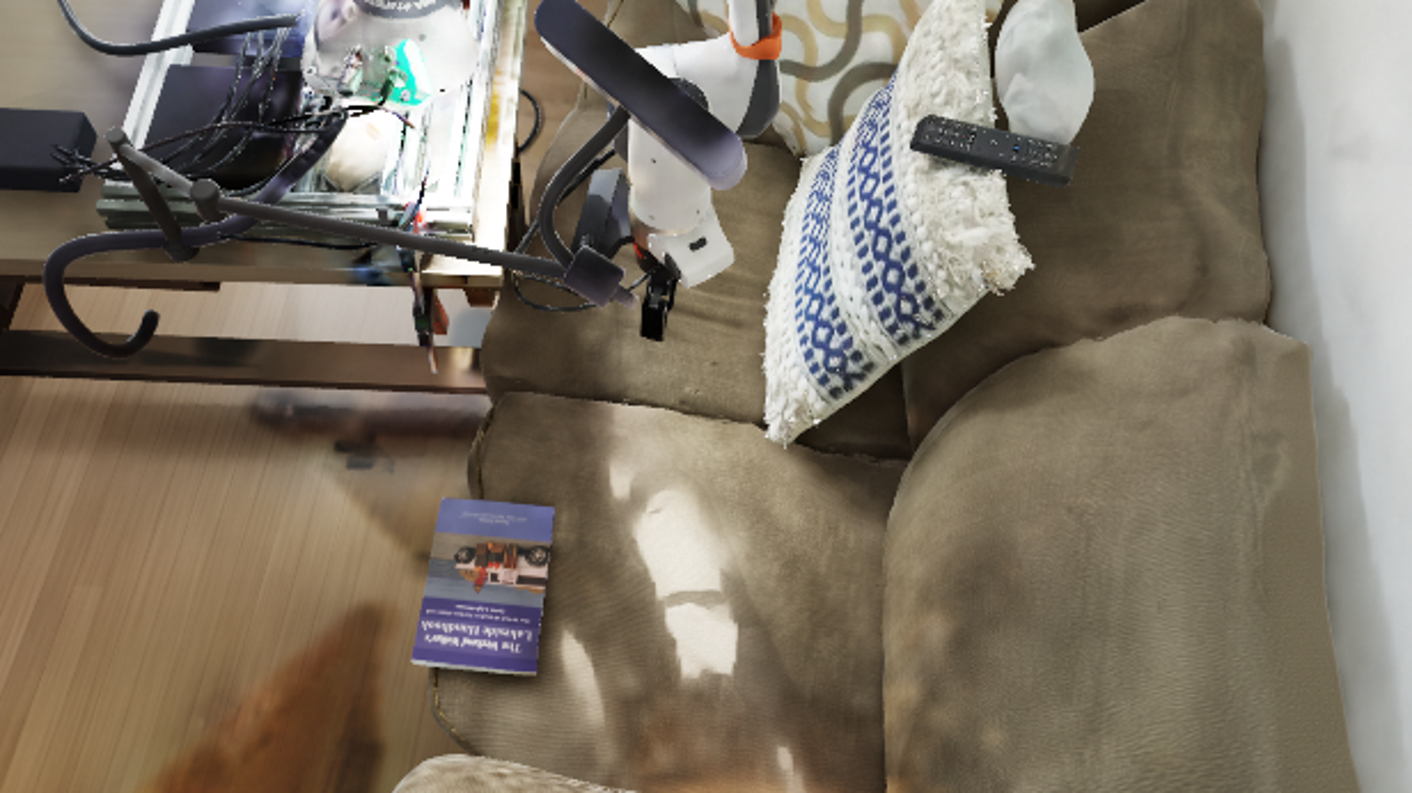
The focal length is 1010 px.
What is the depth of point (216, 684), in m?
1.779
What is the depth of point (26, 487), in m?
1.933
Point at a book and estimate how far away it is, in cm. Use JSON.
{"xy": [489, 562], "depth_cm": 132.5}
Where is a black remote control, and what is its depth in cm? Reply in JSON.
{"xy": [1048, 166], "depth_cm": 112.7}
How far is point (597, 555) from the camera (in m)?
1.345
